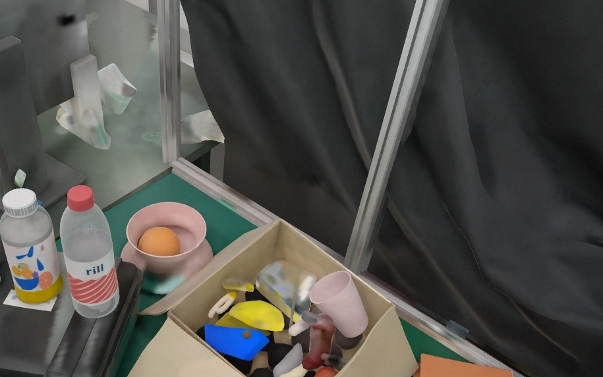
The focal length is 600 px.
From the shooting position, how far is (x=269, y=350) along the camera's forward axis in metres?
0.954

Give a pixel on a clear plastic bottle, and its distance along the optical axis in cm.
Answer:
(87, 248), 75.3 cm

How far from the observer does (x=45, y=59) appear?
115.5 cm

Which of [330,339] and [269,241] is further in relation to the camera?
[269,241]

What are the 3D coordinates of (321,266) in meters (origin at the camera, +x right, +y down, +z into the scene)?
(0.034, 0.136, 1.036)

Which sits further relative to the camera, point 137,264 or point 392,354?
point 137,264

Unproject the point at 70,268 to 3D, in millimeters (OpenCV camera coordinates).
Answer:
(-301, 104, 782)

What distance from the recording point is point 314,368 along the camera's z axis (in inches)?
35.45

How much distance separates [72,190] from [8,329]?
0.248 metres

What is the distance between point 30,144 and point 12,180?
74 millimetres

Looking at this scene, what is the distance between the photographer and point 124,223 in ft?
3.818

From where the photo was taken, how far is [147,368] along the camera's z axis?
0.851m

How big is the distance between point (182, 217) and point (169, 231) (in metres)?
0.047

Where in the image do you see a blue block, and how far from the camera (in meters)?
(242,338), 0.897 meters

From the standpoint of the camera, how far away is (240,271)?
40.24 inches

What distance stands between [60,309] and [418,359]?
579 mm

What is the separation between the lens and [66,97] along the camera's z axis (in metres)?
1.249

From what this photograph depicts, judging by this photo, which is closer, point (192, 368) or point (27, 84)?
point (192, 368)

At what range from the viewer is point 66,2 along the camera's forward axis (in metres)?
1.134
